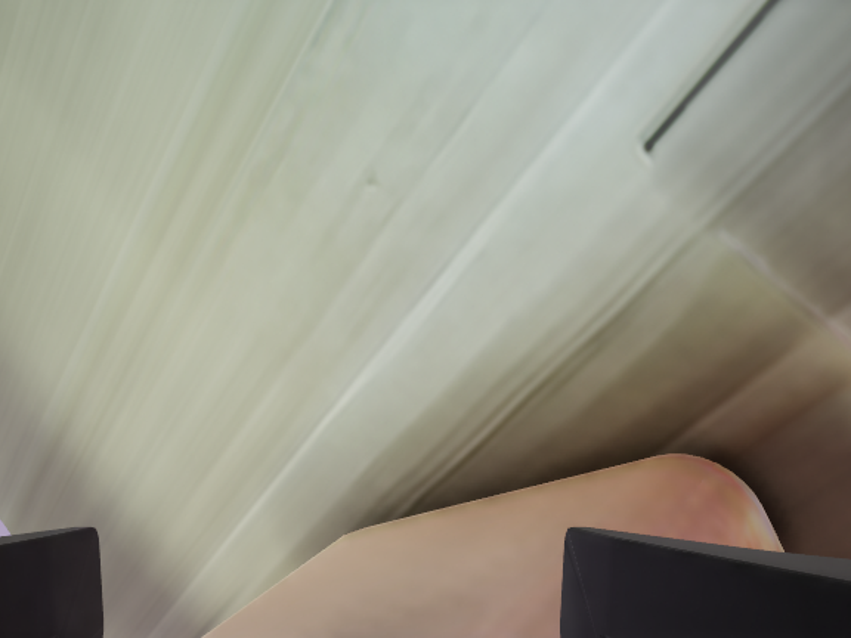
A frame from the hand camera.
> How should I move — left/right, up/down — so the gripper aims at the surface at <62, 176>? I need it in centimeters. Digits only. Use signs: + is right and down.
-13.2, -3.5
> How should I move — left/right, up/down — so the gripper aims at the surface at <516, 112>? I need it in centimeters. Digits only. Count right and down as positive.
+5.6, -5.9
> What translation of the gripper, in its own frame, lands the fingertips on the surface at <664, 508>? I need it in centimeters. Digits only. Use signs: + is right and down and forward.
+8.6, +4.4, +12.3
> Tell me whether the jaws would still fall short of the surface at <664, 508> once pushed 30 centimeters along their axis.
no
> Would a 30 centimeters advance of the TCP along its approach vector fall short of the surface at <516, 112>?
no
